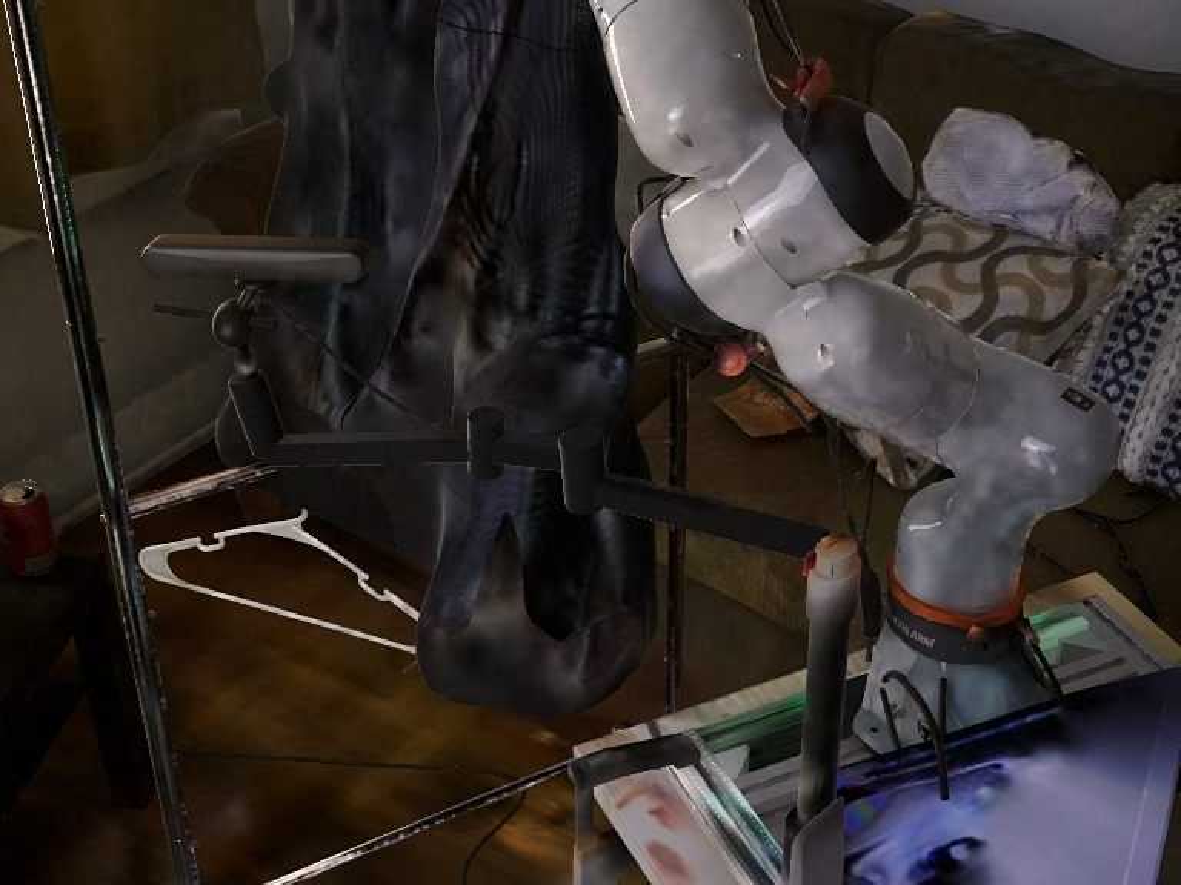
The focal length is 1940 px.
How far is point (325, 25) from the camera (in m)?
1.861
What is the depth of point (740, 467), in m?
2.794
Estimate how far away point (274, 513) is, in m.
3.428
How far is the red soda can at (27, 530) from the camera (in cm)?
265.5
